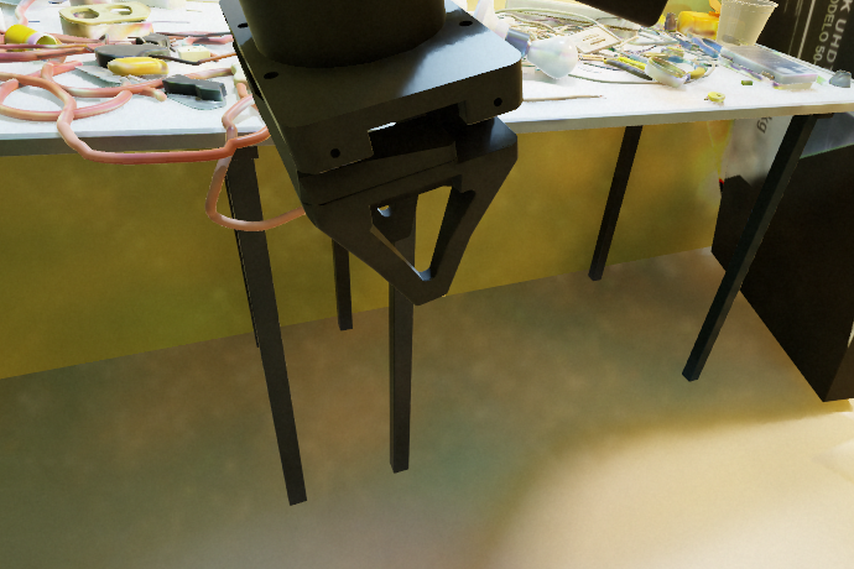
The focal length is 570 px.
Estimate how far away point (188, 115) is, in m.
0.586
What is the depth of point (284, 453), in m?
0.974
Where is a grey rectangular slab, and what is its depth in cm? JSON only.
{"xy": [787, 76], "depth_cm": 96.1}
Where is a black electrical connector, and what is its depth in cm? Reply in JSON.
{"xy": [176, 87], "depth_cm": 61.7}
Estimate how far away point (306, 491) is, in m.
1.093
